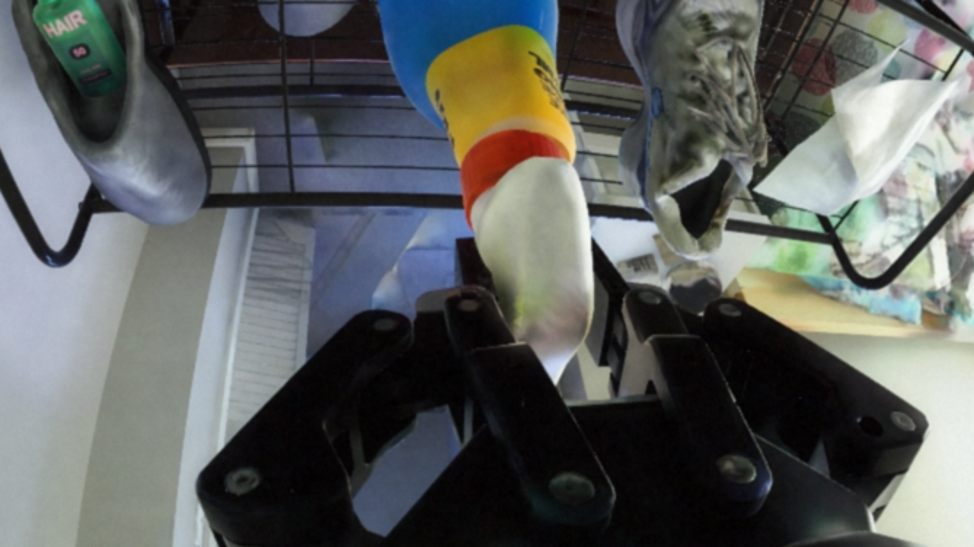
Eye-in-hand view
Is the small green bottle seen at 74,24 at a distance of less than 60 centimetres from the tips of the gripper fingers?
=> yes
Fingertips to the sneaker seen at 696,182, what's the distance? No need to be exact. Don't use digits.
=> thirty-six centimetres
